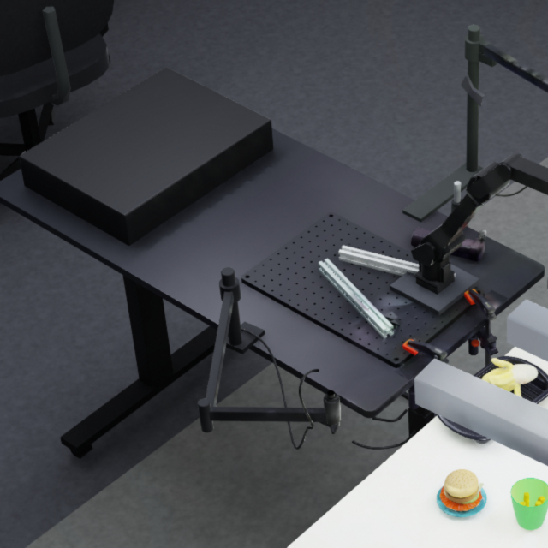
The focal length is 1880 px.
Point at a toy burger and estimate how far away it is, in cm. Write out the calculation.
Position in the image: (452, 492)
Edge pixels: (454, 510), (470, 471)
Apparent size = sqrt((470 - 454)^2 + (510 - 471)^2) = 42 px
Actual size: about 8.1 cm
Distance from the camera = focal length * actual size / apparent size = 1880 * 8.1 / 42 = 362.6 cm
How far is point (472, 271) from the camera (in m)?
4.193
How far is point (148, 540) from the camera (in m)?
4.664
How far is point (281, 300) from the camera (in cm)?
410.1
